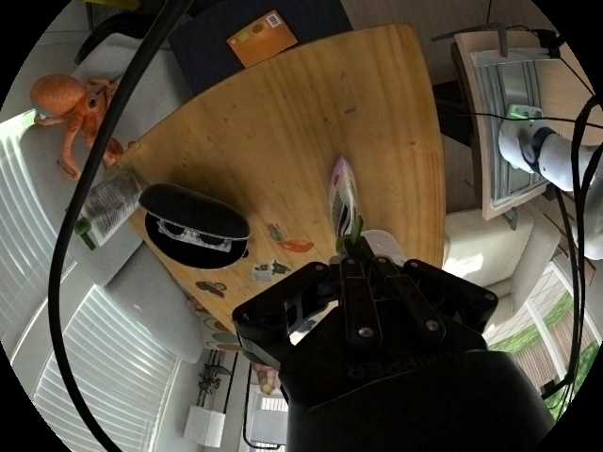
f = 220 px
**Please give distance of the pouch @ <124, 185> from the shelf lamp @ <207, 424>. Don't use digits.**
one hundred eighty-one centimetres

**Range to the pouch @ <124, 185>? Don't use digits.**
twenty-five centimetres

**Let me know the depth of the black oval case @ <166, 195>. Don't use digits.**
twenty-two centimetres

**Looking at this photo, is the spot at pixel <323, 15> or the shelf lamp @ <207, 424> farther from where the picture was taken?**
the shelf lamp @ <207, 424>

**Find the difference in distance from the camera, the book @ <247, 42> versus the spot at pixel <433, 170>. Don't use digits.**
twenty-nine centimetres

